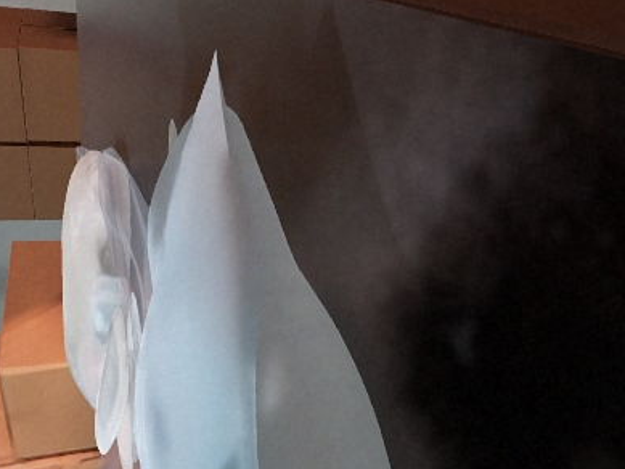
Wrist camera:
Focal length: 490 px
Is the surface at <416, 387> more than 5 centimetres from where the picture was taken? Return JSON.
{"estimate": true}
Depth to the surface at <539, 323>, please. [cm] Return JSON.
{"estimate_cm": 8.4}
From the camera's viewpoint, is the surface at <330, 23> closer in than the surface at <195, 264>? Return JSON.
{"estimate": false}
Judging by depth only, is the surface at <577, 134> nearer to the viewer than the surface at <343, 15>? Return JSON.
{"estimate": true}
